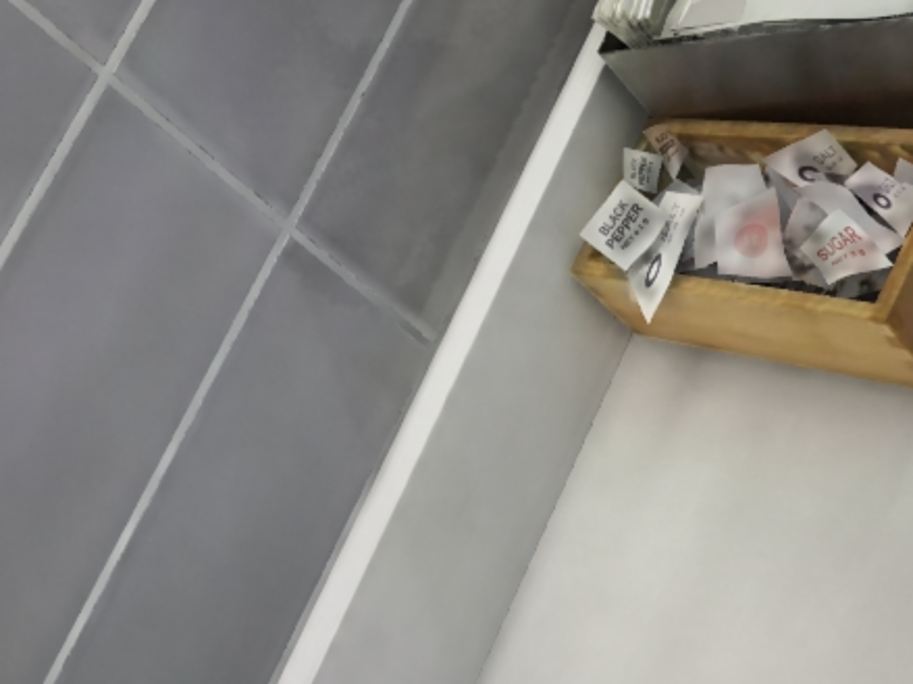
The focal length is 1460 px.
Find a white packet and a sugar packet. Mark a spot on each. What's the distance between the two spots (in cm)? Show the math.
White packet: at (747, 225), depth ≈ 64.4 cm
Sugar packet: at (832, 242), depth ≈ 60.7 cm
Offset across the image ≈ 3.0 cm
Depth offset = 64.4 − 60.7 = 3.7 cm
Total distance = √(offset across the image² + depth offset²) = √(3.0² + 3.7²) = 4.8 cm
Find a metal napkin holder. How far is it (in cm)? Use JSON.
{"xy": [905, 63], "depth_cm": 59.2}
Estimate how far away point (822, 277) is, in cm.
62.6
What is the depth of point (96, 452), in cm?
55.9
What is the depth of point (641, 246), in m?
0.659
